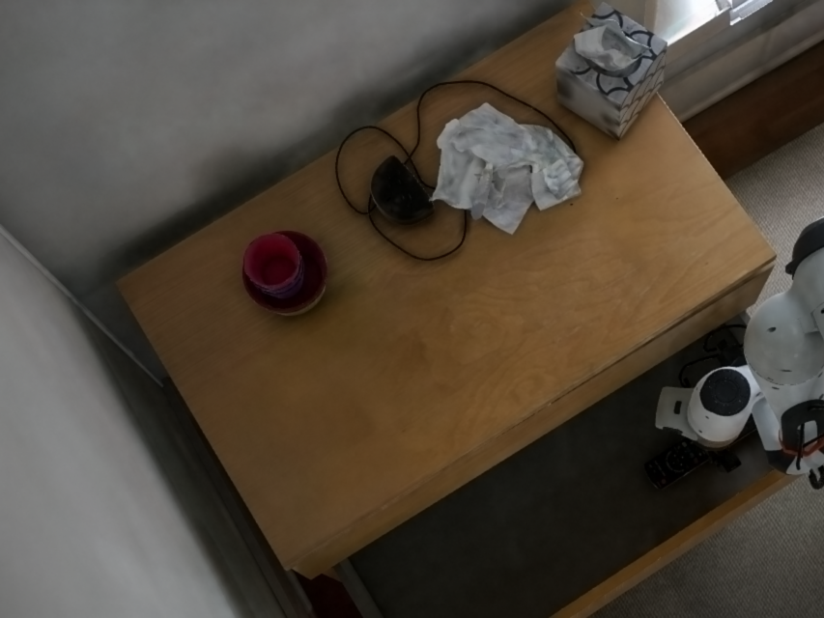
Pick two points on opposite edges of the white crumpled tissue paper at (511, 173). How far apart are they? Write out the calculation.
Actual size: about 20.6 cm
Edges: (436, 143), (571, 197)
Apparent size = sqrt((571 - 436)^2 + (197 - 143)^2) = 145 px
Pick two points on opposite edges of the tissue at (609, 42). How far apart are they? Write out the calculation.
Actual size: about 5.9 cm
Edges: (597, 63), (619, 26)
Apparent size = sqrt((619 - 597)^2 + (63 - 26)^2) = 43 px
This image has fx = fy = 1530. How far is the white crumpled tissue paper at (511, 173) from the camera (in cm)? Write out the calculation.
Depth = focal length * actual size / apparent size = 1530 * 20.6 / 145 = 217.4 cm
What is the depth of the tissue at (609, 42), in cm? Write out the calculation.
Depth = focal length * actual size / apparent size = 1530 * 5.9 / 43 = 209.9 cm
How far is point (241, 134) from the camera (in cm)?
211.9
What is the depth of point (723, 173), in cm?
299.7
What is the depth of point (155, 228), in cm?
221.8
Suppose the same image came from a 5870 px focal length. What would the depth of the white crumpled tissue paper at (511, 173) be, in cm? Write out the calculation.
Depth = focal length * actual size / apparent size = 5870 * 20.6 / 145 = 833.9 cm
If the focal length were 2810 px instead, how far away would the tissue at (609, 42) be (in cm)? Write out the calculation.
Depth = focal length * actual size / apparent size = 2810 * 5.9 / 43 = 385.6 cm
